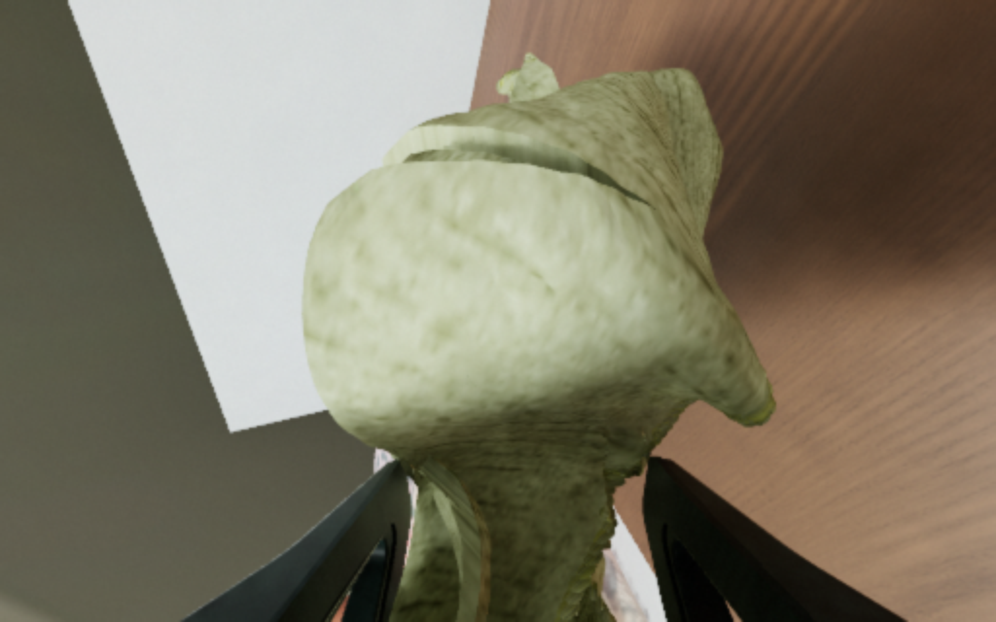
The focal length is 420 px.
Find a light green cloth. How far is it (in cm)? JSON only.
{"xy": [506, 345], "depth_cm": 4.7}
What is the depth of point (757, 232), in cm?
22.8
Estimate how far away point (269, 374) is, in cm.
67.2
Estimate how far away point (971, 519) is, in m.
0.170
